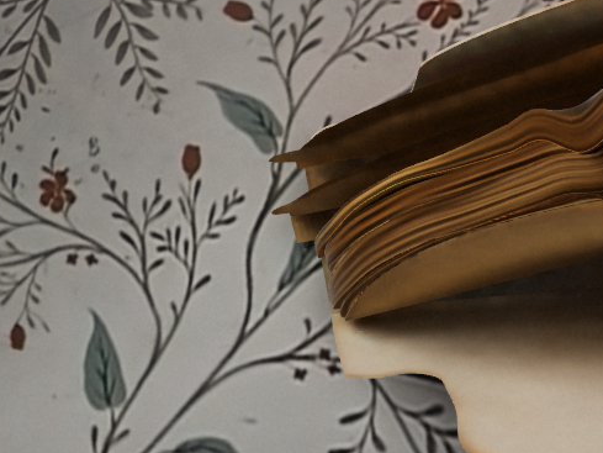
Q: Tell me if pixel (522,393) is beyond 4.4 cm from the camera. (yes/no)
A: yes
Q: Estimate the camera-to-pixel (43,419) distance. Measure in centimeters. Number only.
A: 18.7
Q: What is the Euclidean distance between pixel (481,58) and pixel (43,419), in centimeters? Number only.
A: 18.1
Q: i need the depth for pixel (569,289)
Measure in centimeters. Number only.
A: 15.1
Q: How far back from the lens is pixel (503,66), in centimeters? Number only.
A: 7.3
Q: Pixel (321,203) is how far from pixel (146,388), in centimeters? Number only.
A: 9.1
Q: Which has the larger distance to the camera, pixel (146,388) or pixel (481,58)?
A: pixel (146,388)
